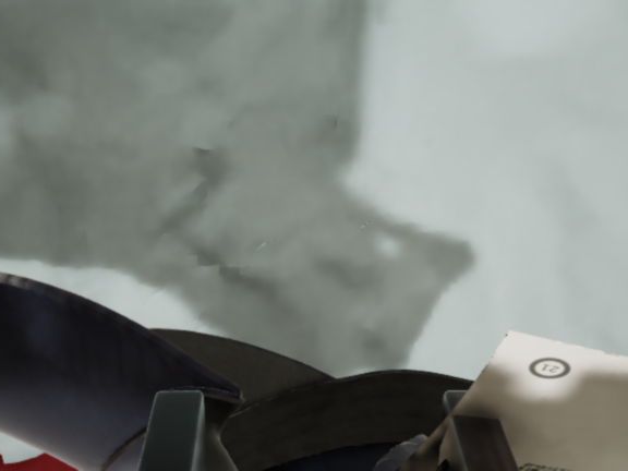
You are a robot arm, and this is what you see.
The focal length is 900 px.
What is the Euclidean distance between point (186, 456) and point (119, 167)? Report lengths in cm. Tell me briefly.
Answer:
Best guess: 28.2 centimetres.
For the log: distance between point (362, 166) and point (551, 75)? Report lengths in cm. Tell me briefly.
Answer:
My estimate is 8.9 centimetres.
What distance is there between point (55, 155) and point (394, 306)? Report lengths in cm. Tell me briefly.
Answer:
Looks like 17.0 centimetres.
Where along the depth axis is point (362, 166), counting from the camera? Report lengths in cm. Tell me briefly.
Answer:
Maybe 40.4 centimetres.
